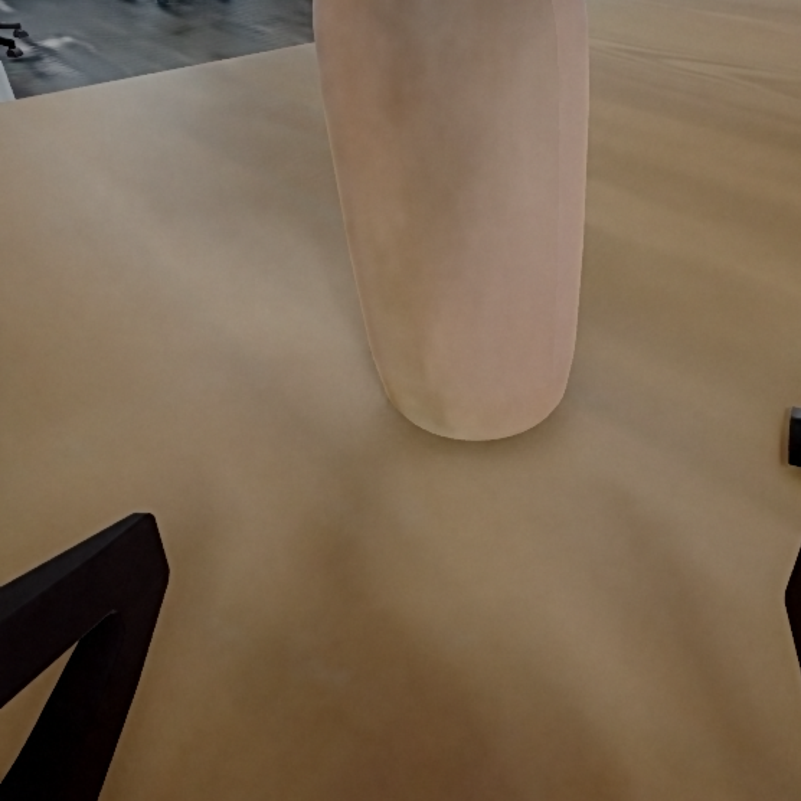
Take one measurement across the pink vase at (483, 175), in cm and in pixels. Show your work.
Real size ≈ 5.4 cm
Endpoints: (336, 175), (586, 175)
Apparent size = 586 - 336 = 250 px
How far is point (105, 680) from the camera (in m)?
0.10
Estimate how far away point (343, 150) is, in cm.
15.0
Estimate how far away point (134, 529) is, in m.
0.10
